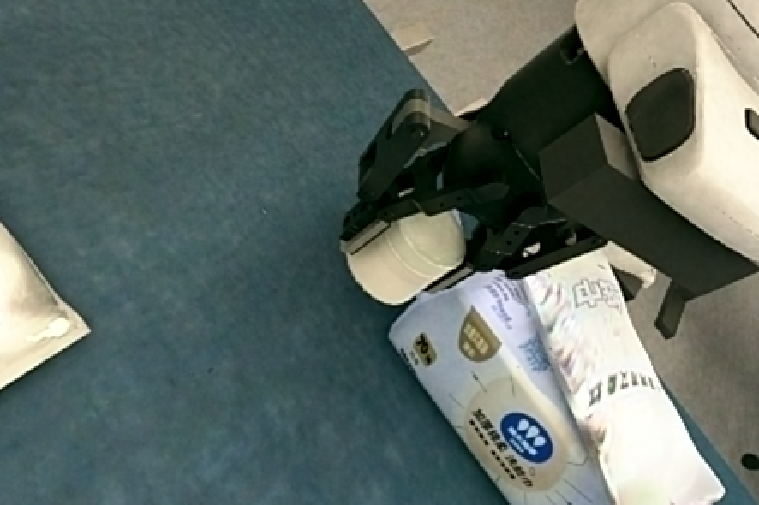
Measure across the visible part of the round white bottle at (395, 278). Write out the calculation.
True size: about 4.1 cm
Edges: (361, 250), (415, 294)
Size in pixels = sqrt((415 - 361)^2 + (294 - 250)^2) = 70 px
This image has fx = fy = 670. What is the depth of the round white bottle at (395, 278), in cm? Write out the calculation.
Distance = focal length * true size / size in pixels = 670 * 4.1 / 70 = 39.2 cm
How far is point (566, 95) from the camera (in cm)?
27.1
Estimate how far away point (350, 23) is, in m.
0.714
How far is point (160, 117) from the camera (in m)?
0.486
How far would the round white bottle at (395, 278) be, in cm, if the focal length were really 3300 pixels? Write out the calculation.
Distance = focal length * true size / size in pixels = 3300 * 4.1 / 70 = 193.3 cm
